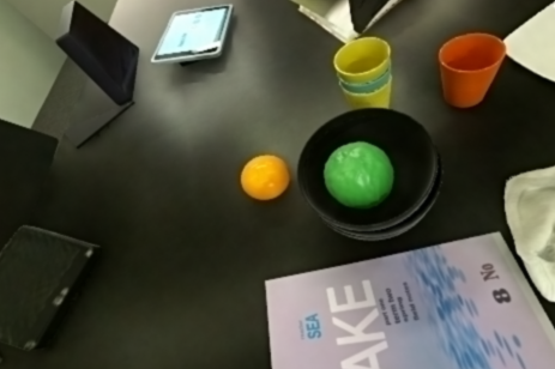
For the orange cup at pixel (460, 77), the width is 0.079m.
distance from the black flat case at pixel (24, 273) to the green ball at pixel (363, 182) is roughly 0.666m
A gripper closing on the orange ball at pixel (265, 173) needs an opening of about 0.075m.
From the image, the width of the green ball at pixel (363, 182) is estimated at 0.078m.
